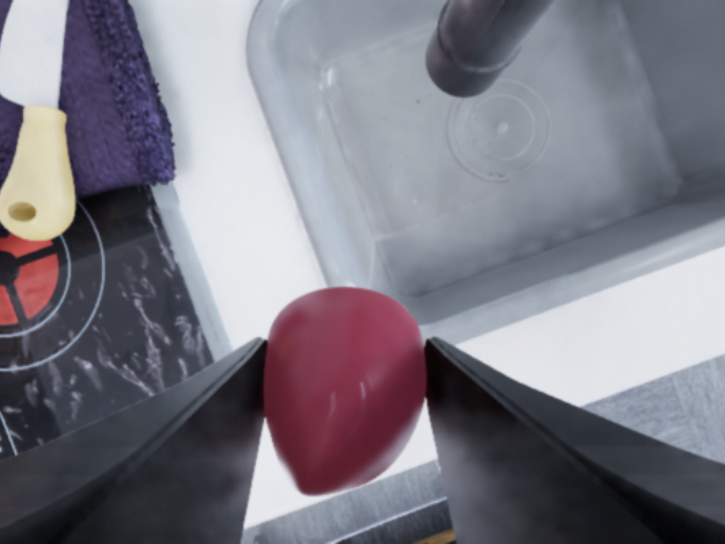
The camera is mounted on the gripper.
Prompt: The dark red toy at [320, 399] and the spot at [380, 267]: distance? I need it in centimetres. A rough figure will do. Reply in plain English.
Response: Roughly 18cm in a straight line.

Prompt: Which one is more distant from the lens: the dark red toy at [320, 399] or the knife at [31, 178]? Reply in plain English.
Response: My answer is the knife.

Prompt: Looking at this photo, would you say the spot at [25, 94] is nearer to the camera than the spot at [693, 97]?
Response: Yes.

Prompt: Check if the spot at [146, 90] is closer to camera than the spot at [272, 392].
Response: No.

